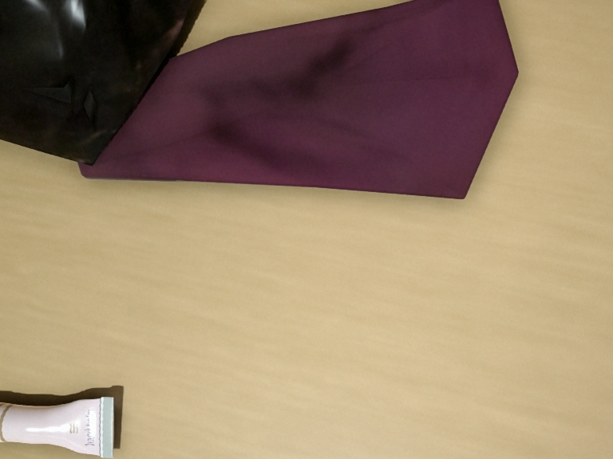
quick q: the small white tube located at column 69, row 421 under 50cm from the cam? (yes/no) Yes
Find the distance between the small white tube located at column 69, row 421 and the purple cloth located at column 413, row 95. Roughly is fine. 19cm
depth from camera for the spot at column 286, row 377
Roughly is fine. 27cm
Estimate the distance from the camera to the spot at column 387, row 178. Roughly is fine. 27cm
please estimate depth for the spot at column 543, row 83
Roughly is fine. 27cm
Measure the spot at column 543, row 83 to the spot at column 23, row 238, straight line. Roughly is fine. 24cm
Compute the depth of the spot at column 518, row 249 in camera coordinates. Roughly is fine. 26cm
